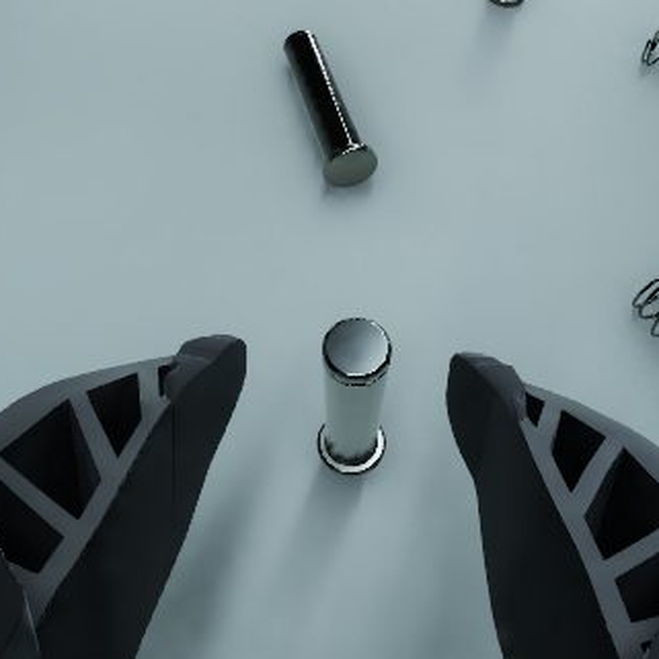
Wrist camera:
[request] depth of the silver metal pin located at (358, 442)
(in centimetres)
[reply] 15.4 centimetres
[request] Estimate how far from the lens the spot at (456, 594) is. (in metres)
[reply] 0.160 metres
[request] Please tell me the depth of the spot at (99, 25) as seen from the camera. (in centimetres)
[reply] 24.2 centimetres
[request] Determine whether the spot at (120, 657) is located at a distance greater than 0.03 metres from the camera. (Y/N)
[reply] Y
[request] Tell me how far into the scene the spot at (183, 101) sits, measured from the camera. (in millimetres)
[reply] 224 millimetres
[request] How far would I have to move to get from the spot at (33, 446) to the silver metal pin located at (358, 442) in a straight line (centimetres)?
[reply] 8.4 centimetres
